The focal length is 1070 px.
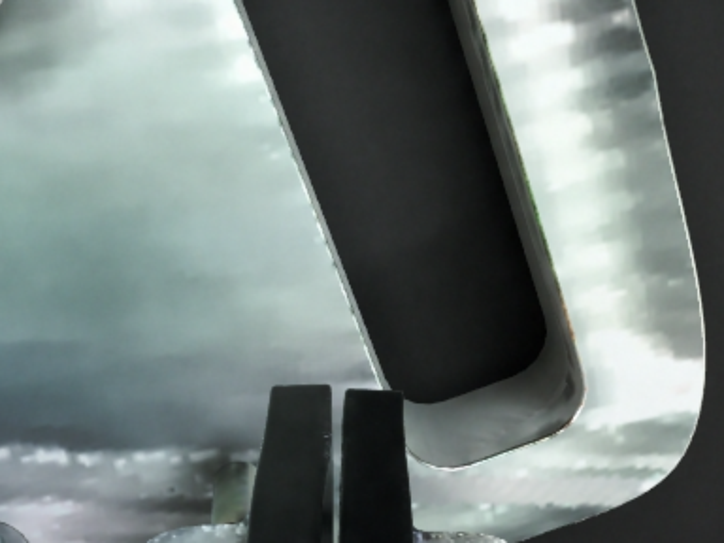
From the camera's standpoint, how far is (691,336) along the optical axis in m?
0.16

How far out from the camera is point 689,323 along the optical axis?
156 mm

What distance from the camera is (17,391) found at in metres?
0.15

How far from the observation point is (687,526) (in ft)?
0.64

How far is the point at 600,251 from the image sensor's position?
0.15 meters

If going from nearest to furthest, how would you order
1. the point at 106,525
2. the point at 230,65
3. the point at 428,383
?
1. the point at 230,65
2. the point at 106,525
3. the point at 428,383

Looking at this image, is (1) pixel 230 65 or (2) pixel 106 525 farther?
(2) pixel 106 525

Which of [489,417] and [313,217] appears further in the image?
[489,417]

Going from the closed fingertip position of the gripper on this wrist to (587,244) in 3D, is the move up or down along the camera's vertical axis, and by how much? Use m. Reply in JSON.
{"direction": "up", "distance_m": 0.027}

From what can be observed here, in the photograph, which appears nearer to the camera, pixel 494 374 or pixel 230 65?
pixel 230 65

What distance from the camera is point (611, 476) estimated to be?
0.539ft

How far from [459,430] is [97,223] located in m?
0.07

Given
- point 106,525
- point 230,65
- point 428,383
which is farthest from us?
point 428,383

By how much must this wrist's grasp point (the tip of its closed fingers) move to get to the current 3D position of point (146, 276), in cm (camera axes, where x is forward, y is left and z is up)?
(1.1, 2.6, 2.3)

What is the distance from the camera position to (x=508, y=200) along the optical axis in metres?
0.17

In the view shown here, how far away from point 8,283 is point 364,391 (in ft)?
0.17

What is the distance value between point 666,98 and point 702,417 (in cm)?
5.8

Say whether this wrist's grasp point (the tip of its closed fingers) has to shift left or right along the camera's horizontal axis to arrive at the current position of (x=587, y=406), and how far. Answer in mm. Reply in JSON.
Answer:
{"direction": "right", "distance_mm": 36}

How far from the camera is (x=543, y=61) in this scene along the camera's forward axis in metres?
0.14

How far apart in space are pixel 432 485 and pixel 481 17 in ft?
0.23

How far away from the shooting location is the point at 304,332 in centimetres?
15.0

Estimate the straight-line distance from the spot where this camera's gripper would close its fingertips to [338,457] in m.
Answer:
0.02

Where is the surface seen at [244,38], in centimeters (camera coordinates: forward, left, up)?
(13.5, 1.5, 2.9)

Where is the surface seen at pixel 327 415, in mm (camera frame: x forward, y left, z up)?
(121, 4, -16)

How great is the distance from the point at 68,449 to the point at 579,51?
89mm

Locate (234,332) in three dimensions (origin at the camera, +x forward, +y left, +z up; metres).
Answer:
(0.149, 0.018, -0.008)

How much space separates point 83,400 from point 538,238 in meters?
0.07
